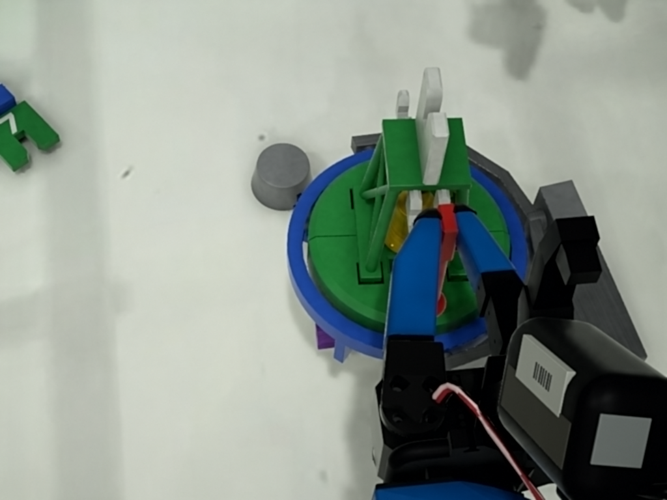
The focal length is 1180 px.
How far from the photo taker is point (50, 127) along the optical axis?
0.661 metres

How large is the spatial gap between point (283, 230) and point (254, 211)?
20mm

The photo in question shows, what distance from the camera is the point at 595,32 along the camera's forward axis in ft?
2.405

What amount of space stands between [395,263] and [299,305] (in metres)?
0.237

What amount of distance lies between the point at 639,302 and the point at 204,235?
241 millimetres

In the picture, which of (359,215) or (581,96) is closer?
(359,215)

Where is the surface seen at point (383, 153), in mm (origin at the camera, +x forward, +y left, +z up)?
(472, -20, 38)

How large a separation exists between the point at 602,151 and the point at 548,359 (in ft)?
1.430

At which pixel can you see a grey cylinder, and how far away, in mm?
(283, 172), 648 mm

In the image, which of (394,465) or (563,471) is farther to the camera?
(394,465)

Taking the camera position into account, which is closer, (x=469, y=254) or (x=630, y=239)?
(x=469, y=254)

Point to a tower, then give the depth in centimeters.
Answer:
[437, 154], 43.4 centimeters

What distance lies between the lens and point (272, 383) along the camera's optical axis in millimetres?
610

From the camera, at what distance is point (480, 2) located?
73.9 centimetres

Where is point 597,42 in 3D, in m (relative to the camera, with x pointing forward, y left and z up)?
(0.729, -0.163, 0.128)

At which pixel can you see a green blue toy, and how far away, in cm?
(16, 120), 66.2 cm

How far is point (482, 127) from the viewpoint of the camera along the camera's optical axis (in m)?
0.694

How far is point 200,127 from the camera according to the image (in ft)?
2.242

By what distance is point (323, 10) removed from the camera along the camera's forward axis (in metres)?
0.730

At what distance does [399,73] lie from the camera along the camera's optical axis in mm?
710
